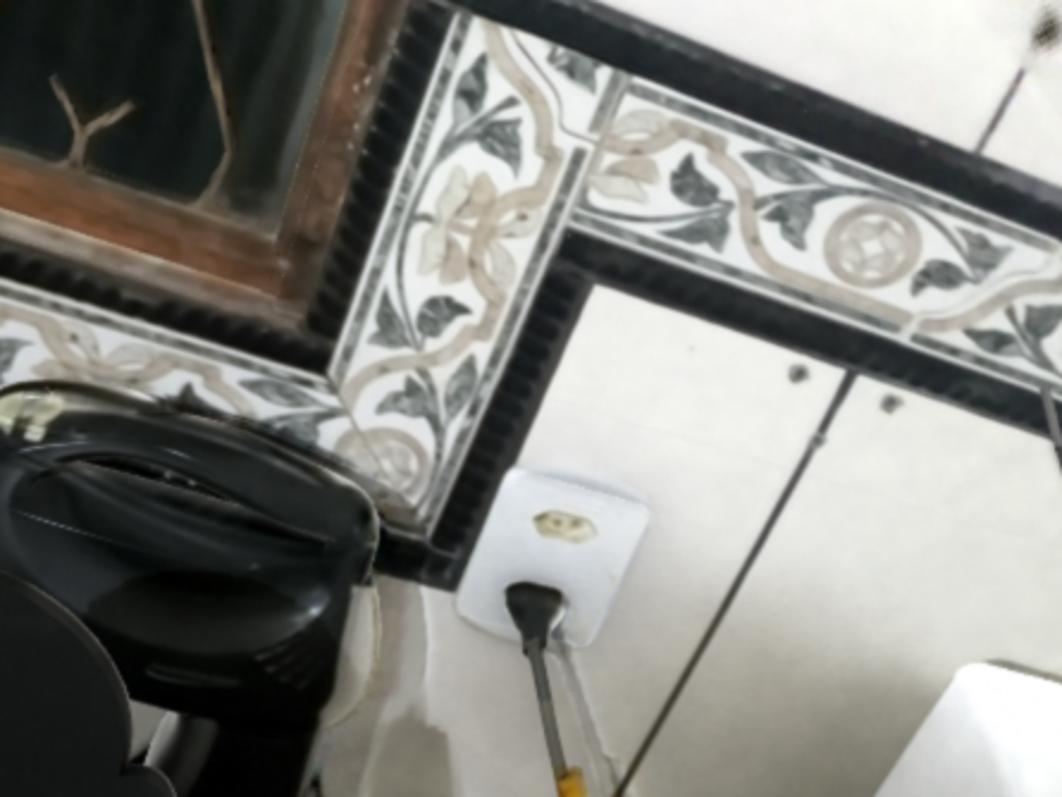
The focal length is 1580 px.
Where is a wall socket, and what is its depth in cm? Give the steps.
Pixel: (595, 530)
Opposite edges: (482, 530), (615, 587)
Size in the image = sqrt((615 - 482)**2 + (587 - 530)**2) = 145 px
True size ~ 8.7 cm
Depth = focal length * true size / size in the image = 1580 * 8.7 / 145 = 94.8 cm
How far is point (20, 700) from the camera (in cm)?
55.7
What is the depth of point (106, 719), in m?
0.557
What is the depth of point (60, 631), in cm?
54.0
